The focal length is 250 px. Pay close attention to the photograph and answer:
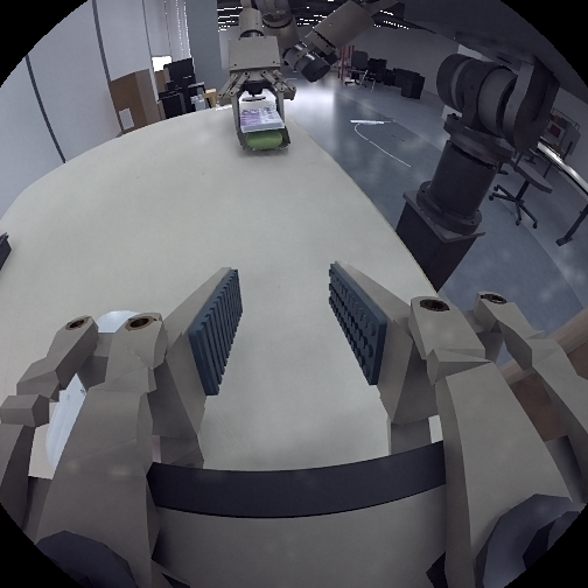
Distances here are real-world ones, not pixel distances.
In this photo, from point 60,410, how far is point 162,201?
0.735ft

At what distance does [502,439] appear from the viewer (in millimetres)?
14

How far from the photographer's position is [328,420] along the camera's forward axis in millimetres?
119

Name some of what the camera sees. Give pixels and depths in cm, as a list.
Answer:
- soap box (267, 113): 29.7 cm

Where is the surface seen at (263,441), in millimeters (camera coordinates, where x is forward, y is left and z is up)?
(112, 16, -76)

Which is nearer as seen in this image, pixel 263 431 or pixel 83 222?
pixel 263 431

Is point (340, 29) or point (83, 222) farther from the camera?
point (340, 29)

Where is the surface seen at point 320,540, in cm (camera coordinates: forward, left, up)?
(1.2, -0.2, -1.9)

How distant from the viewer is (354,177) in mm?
1738

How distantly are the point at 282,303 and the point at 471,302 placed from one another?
1359 mm

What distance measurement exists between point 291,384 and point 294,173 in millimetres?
222

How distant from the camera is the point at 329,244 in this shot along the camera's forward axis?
0.190 metres

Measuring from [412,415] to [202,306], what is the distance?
0.057 meters

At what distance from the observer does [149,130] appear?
413 mm

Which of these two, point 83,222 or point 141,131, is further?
point 141,131

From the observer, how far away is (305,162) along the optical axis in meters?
0.271

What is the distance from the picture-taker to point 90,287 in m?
0.166

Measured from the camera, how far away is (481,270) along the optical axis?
48.93 inches
